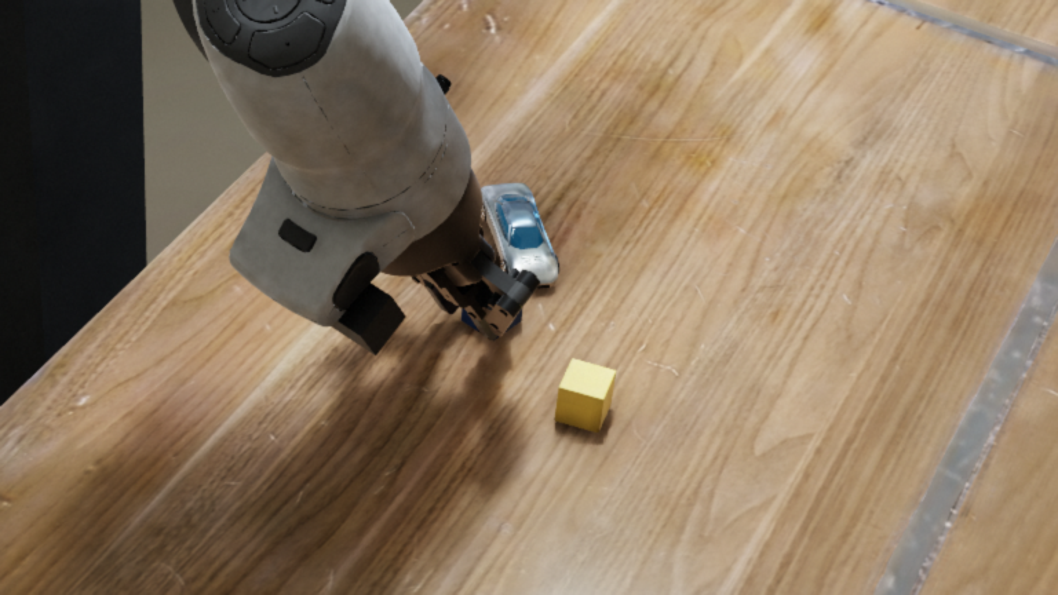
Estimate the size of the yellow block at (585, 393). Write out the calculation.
Real size ≈ 3.5 cm
Edge pixels: (576, 426), (593, 365)
Apparent size = √((593 - 576)² + (426 - 365)²) = 63 px
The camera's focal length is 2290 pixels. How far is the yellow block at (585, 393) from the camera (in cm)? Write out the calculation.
Distance = focal length · real size / apparent size = 2290 · 3.5 / 63 = 127.2 cm
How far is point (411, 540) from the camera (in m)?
1.19
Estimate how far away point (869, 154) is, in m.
1.48
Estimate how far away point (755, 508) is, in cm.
123.1
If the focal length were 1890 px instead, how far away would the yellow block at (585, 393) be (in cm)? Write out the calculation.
Distance = focal length · real size / apparent size = 1890 · 3.5 / 63 = 105.0 cm
